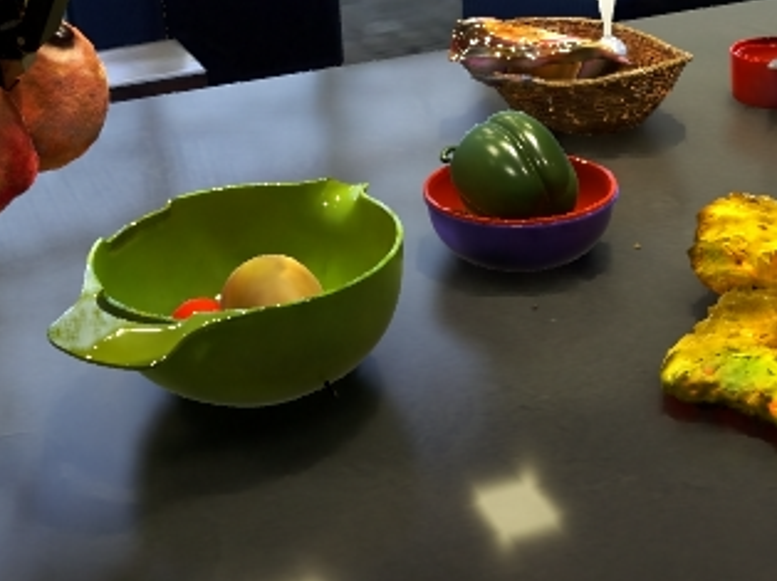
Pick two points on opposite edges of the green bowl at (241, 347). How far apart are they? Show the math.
Physical size ≈ 18.2 cm
Edges: (72, 307), (400, 285)
Size in pixels = √((400 − 72)² + (307 − 285)²) = 329 px
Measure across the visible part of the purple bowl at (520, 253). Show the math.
Physical size ≈ 11.3 cm
Edges: (443, 240), (608, 225)
Size in pixels = √((608 − 443)² + (240 − 225)²) = 166 px
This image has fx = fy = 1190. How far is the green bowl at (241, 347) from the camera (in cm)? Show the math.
Distance from the camera = focal length × physical size ÷ size in pixels = 1190 × 18.2 ÷ 329 = 65.8 cm
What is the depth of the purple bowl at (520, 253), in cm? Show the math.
Distance from the camera = focal length × physical size ÷ size in pixels = 1190 × 11.3 ÷ 166 = 81.0 cm
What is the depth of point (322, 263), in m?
0.784
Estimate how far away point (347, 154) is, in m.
1.097
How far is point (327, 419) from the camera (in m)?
0.685
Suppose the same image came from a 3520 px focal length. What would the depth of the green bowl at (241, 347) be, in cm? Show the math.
Distance from the camera = focal length × physical size ÷ size in pixels = 3520 × 18.2 ÷ 329 = 194.7 cm
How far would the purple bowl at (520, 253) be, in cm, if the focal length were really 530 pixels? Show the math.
Distance from the camera = focal length × physical size ÷ size in pixels = 530 × 11.3 ÷ 166 = 36.1 cm
